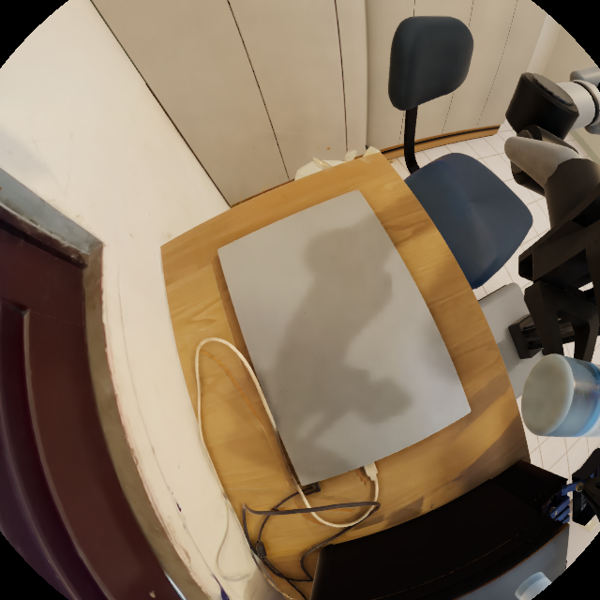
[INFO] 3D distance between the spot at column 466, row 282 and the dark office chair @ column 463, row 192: 56.6cm.
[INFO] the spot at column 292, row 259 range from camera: 36.4cm.
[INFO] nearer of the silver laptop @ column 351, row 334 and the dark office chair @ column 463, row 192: The silver laptop.
